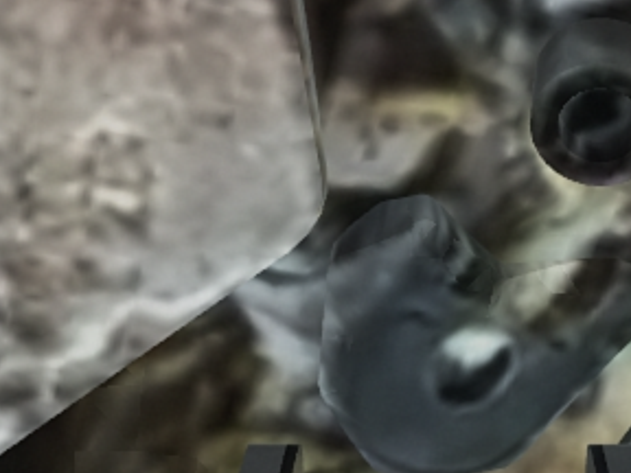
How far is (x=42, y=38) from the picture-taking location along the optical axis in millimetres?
237

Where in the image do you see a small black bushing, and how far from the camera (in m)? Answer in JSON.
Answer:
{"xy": [612, 114], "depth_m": 0.282}

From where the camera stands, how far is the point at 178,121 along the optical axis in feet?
0.804

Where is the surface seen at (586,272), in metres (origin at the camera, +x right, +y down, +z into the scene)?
(0.055, 0.007, 0.327)

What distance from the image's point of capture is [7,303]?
0.864 feet

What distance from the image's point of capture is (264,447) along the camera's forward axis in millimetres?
209

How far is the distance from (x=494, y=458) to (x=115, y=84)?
136 mm

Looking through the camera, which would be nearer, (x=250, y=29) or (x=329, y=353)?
(x=250, y=29)

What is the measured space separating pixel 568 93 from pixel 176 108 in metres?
0.071

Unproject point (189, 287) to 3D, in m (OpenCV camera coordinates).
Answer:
(-0.020, 0.008, 0.262)

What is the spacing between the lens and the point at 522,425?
0.335 metres

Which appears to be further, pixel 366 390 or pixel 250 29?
pixel 366 390

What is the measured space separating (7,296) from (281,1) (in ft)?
0.224

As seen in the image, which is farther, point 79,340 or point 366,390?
point 366,390

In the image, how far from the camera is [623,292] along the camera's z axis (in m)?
0.328

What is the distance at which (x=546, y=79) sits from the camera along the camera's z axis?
27.4 centimetres

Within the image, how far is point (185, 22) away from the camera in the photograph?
0.236 metres

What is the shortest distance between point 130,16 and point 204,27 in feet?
0.035
